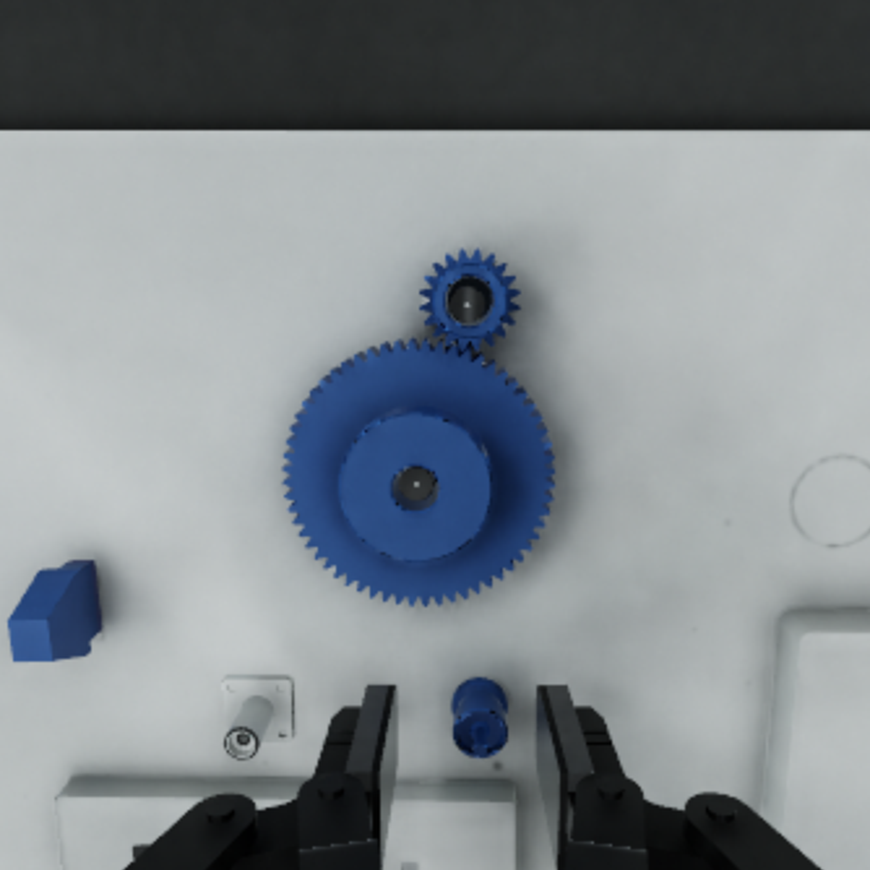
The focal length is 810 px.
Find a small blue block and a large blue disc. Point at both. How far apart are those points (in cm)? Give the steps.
Small blue block: pixel (61, 621), depth ≈ 18.1 cm
Large blue disc: pixel (504, 433), depth ≈ 18.3 cm
Difference across the image ≈ 10.7 cm
Depth difference = 18.3 − 18.1 = 0.2 cm
Total distance = √(difference across the image² + depth difference²) = √(10.7² + 0.2²) = 10.7 cm
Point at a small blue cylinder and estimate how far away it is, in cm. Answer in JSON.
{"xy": [483, 722], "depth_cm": 19.3}
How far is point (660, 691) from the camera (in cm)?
20.5
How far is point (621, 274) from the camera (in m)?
0.186
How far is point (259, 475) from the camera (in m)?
0.196
